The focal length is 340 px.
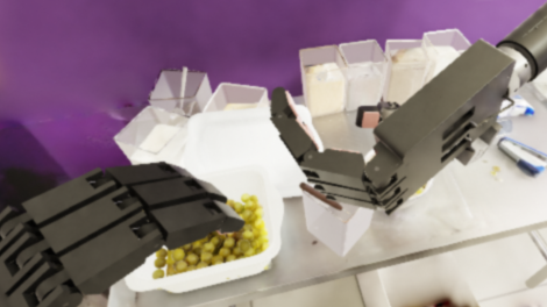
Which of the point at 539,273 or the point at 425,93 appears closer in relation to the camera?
the point at 425,93

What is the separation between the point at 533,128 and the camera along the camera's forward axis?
718 millimetres

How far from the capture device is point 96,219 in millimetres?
287

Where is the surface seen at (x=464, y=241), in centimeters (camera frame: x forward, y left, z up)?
(57.4, -35.4, -16.3)

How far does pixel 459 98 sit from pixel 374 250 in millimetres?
394

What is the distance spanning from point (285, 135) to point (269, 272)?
0.35 m

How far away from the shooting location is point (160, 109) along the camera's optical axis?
694 mm

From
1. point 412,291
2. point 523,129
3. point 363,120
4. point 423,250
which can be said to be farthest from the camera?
point 412,291

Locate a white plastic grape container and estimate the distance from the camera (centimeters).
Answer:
[269, 199], 57.5 centimeters

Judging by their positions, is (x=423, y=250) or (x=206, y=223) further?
(x=423, y=250)

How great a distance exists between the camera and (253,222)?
651 millimetres

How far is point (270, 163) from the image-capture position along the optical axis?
2.174 ft

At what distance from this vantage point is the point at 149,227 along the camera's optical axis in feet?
0.93

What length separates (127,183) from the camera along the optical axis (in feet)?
1.06

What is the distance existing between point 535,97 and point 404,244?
1.891ft

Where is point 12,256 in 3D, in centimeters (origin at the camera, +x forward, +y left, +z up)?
(27.3, 17.6, -7.2)

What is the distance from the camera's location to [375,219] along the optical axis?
24.68 inches

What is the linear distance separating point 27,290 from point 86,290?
0.03 m
